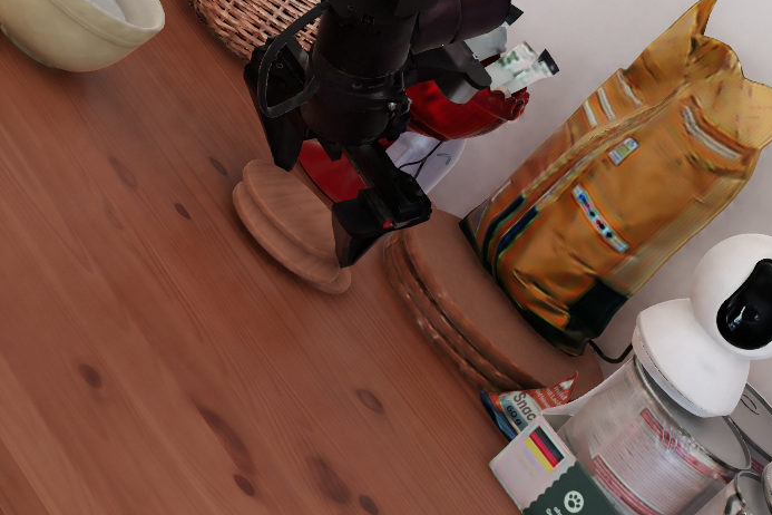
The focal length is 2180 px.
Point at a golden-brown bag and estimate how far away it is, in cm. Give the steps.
Position in the image: (691, 96)
Opposite edges: (509, 299), (742, 71)
Apparent span = sqrt((742 - 509)**2 + (299 - 71)**2) = 326 px
Actual span ~ 23.1 cm
Distance from the camera = focal length * actual span / apparent span = 2180 * 23.1 / 326 = 154.5 cm
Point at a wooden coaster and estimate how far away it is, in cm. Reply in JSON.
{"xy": [276, 192], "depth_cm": 143.1}
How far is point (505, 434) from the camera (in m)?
1.450
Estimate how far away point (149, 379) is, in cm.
114.9
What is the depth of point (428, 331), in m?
1.484
